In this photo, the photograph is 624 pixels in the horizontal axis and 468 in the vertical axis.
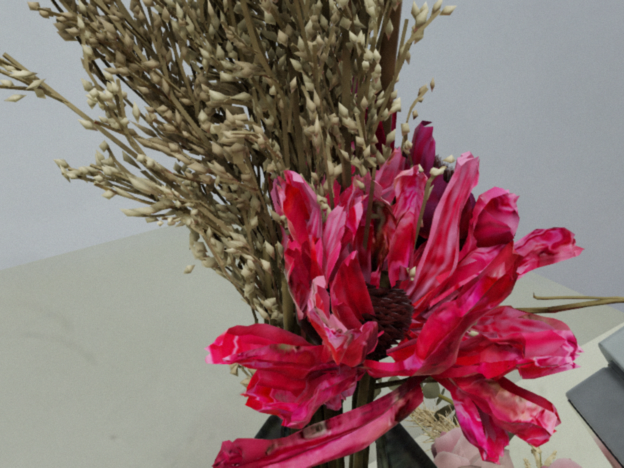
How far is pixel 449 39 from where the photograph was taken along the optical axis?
1.00 m

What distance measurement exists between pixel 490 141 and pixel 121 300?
64.6 centimetres

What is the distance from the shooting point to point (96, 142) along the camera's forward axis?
75.3 cm

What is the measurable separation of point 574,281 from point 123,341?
0.98 metres

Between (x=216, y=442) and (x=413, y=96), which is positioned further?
(x=413, y=96)

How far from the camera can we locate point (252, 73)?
104 millimetres

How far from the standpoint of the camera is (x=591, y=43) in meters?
1.19

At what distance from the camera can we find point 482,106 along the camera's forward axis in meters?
1.08

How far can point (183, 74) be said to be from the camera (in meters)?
0.11

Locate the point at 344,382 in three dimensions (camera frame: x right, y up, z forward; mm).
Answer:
(4, -20, 108)

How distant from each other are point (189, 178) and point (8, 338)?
511 mm

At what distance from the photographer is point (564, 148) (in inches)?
48.23

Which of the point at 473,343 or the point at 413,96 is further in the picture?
the point at 413,96

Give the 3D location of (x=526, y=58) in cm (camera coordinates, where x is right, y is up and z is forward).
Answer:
(29.4, 24.1, 110.3)

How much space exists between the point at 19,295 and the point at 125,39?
578mm

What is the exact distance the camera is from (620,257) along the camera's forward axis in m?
1.44

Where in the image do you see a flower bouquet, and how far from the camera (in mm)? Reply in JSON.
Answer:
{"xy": [393, 263], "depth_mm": 118}

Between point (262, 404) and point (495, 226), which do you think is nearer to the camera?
point (262, 404)
